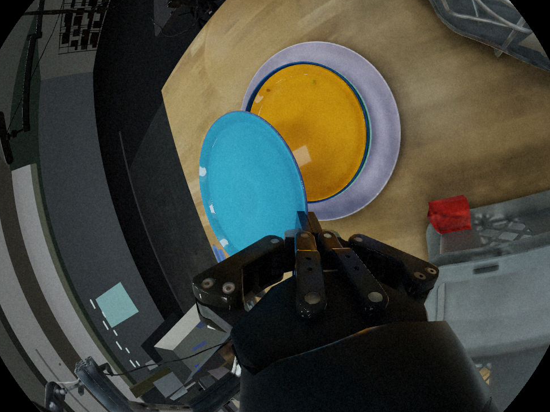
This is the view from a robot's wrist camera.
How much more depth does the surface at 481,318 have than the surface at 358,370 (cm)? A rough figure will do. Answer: 14
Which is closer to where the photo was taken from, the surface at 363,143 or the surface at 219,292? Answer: surface at 219,292
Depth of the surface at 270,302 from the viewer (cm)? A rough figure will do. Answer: 8
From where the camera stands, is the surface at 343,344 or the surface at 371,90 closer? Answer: surface at 343,344
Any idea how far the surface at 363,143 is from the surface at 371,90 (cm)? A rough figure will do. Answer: 7
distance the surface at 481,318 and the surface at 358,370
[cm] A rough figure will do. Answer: 34
